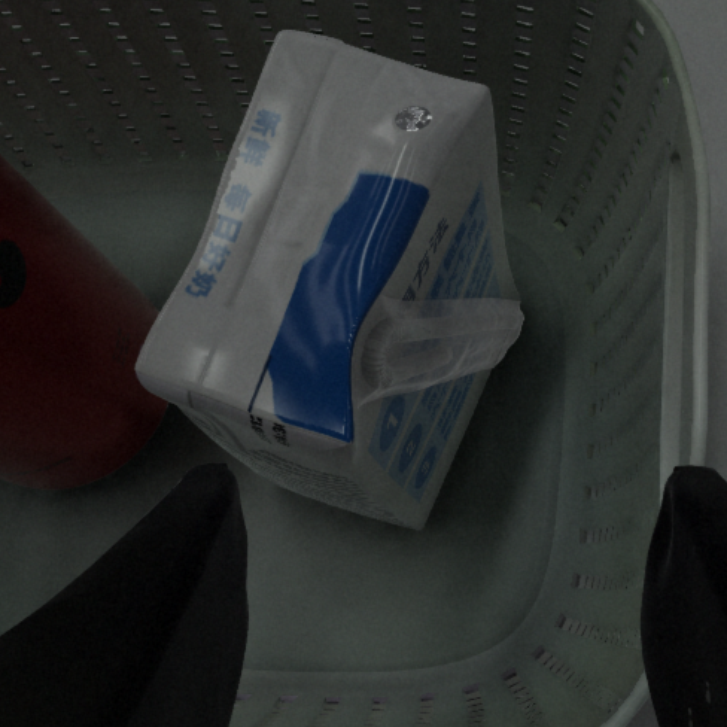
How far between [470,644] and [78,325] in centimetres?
11.3

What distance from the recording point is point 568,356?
26.9 centimetres

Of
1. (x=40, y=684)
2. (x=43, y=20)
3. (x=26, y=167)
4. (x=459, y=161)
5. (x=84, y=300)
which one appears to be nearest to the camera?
(x=40, y=684)

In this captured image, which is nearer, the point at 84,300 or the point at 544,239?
the point at 84,300

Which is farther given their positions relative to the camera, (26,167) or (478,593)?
(26,167)

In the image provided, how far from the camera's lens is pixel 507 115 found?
25.0cm

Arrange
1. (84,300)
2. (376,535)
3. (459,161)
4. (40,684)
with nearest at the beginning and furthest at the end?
(40,684) → (459,161) → (84,300) → (376,535)

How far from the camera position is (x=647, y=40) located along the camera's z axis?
19.7cm

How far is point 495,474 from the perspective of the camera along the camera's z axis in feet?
0.869

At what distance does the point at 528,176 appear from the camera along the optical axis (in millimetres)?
266

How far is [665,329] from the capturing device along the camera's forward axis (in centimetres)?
19.2

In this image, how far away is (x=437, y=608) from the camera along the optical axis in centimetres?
25.9

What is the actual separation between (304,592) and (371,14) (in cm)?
13.1

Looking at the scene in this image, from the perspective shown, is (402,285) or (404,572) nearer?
(402,285)

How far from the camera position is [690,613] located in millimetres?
101

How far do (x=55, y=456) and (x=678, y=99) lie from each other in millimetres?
148

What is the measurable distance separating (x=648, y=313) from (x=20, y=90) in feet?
0.520

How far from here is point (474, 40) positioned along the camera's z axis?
0.749 ft

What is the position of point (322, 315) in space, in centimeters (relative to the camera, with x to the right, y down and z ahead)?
(-0.6, -0.7, 16.8)

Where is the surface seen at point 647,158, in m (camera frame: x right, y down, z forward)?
(0.055, -0.040, 0.214)

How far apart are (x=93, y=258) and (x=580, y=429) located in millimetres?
116

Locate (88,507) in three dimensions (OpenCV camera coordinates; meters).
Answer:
(-0.067, 0.035, 0.277)
